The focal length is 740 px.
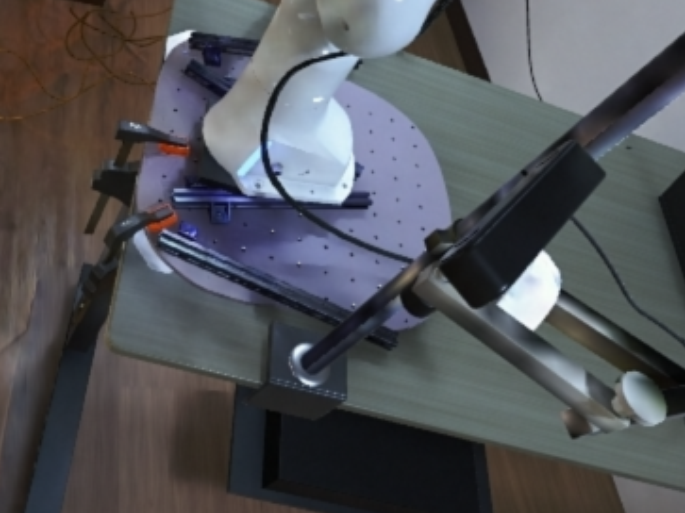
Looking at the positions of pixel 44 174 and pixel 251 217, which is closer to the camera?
pixel 251 217

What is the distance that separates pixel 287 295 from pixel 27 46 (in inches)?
71.54

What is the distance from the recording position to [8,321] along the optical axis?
185.6cm

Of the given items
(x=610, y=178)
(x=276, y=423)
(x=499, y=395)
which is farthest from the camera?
(x=276, y=423)

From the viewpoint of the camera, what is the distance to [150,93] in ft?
8.007

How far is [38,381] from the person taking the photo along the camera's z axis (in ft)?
6.006

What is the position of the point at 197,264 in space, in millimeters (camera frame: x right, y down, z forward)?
(-181, 11, 911)

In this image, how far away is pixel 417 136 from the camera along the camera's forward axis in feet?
4.039

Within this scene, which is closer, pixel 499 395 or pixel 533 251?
pixel 533 251

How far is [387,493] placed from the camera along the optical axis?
168.2cm

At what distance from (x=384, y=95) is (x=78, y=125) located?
134.2 centimetres

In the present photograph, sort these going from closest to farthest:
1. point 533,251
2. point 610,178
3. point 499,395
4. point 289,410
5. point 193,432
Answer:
point 533,251, point 289,410, point 499,395, point 610,178, point 193,432

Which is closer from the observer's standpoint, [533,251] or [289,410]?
[533,251]

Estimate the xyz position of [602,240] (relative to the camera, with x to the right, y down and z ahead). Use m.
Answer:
(0.419, -0.034, 1.335)

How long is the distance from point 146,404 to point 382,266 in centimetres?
112.1

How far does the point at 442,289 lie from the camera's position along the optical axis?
556 mm

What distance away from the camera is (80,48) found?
93.88 inches

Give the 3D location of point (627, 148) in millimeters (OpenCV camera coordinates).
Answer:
(525, -212, 1508)

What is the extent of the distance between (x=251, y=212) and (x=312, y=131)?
147mm

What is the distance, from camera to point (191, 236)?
2.978 feet

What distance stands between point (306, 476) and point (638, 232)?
790mm

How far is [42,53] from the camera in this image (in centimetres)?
229.6

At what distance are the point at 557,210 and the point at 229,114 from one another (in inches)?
21.15
